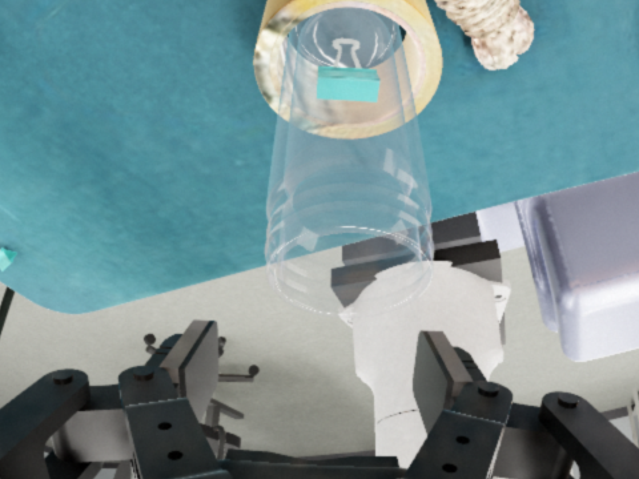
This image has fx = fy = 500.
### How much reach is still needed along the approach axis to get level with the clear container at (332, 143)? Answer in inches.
Looks like 1.6 in.

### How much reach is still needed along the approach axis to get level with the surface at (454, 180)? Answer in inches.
Looks like 10.3 in.

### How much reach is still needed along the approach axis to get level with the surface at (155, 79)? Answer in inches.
Looks like 7.8 in.

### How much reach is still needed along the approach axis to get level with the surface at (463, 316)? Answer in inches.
Looks like 11.3 in.

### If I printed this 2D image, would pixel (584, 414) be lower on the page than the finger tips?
Yes.

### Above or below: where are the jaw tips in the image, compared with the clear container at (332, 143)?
In the image, the jaw tips are below the clear container at (332, 143).

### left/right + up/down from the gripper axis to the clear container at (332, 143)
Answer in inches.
You'd move 0.2 in to the right and 2.5 in up.

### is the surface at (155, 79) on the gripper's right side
No

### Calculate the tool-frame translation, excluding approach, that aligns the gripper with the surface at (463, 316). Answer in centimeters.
The sideways and vertical offset from the gripper's axis to the surface at (463, 316) is 13.2 cm to the right and 9.0 cm down.

